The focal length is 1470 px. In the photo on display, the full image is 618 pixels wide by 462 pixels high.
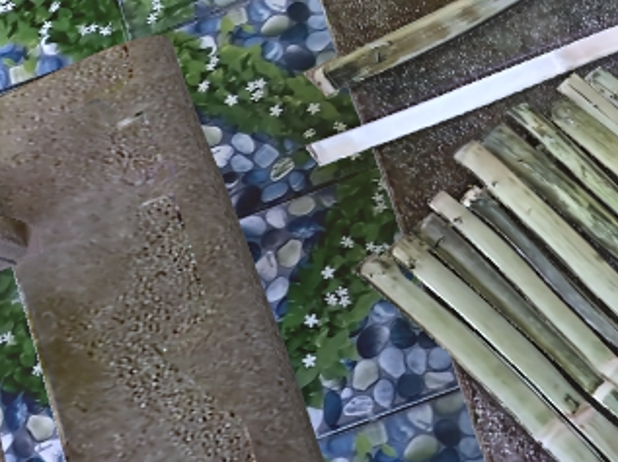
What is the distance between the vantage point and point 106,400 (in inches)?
77.33

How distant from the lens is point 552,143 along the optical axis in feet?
5.578

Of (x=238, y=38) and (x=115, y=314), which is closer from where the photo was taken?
(x=115, y=314)

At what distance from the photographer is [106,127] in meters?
2.124

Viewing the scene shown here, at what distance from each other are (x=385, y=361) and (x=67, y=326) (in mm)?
529

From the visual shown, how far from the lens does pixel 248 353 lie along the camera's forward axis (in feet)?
6.357

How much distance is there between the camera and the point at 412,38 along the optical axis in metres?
1.806

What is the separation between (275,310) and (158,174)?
38.9 centimetres

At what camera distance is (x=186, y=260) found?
200.6cm

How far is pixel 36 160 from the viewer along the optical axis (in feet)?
7.016

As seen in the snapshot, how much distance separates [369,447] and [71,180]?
1.984ft

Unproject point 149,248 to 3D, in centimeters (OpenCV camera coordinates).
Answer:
(-22.0, 2.4, 202.8)

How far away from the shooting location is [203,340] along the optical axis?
76.95 inches

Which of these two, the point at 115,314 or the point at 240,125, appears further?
the point at 240,125

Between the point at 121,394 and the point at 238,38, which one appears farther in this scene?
the point at 238,38

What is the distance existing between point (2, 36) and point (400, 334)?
0.947 metres

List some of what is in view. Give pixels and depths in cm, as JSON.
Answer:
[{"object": "loose bamboo strip", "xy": [463, 10], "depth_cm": 180.4}, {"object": "green bamboo slat panel", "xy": [568, 340], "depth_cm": 161.2}]

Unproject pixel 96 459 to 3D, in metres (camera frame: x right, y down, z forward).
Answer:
(-0.277, 0.295, 1.939)
